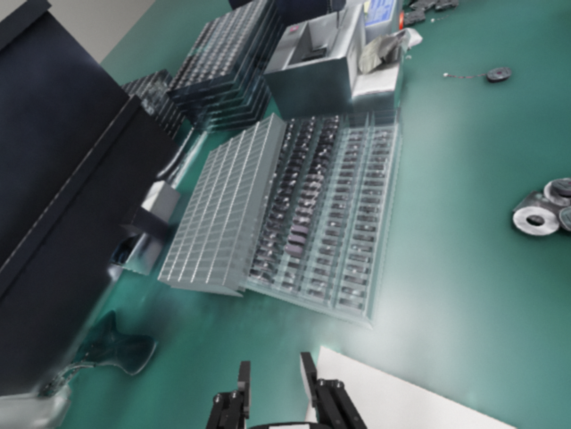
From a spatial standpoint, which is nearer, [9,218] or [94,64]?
[9,218]

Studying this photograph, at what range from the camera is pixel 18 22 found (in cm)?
29.7

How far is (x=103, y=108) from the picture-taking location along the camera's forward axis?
0.410 m

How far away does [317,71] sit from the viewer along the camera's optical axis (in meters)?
0.354

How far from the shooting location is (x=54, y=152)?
1.156 ft

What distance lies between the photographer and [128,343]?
0.371 meters

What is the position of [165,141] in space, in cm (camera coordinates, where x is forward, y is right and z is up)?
(53.1, -28.4, 17.0)

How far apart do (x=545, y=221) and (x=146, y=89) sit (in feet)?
2.658

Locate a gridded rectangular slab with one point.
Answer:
[219, 232]

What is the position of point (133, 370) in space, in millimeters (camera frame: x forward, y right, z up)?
(350, -240, -243)

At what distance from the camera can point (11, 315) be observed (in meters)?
0.324

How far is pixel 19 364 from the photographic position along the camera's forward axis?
1.108 feet

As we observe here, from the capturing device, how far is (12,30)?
0.293 m

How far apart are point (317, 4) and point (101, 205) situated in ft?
2.383

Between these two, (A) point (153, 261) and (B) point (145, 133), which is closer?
(A) point (153, 261)

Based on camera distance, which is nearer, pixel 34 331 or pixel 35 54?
pixel 35 54

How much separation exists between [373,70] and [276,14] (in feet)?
1.237

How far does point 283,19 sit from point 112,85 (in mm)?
520
